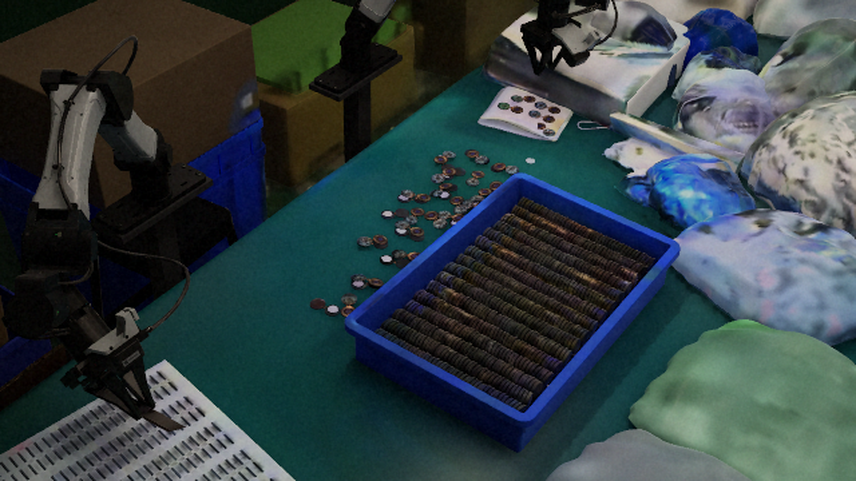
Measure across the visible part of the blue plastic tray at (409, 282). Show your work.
Real span ≈ 31.1 cm
Opposite edges: (441, 236), (593, 366)
Span in the image = √((593 − 441)² + (366 − 236)²) = 200 px
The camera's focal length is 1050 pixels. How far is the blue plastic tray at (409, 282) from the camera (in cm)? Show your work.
Distance from the camera = focal length × real span ÷ span in the image = 1050 × 31.1 ÷ 200 = 163.3 cm
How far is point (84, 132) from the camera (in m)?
1.36
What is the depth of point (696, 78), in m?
2.08
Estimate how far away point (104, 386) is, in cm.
130.9
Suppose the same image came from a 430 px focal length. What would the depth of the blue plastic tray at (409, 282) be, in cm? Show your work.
Distance from the camera = focal length × real span ÷ span in the image = 430 × 31.1 ÷ 200 = 66.9 cm
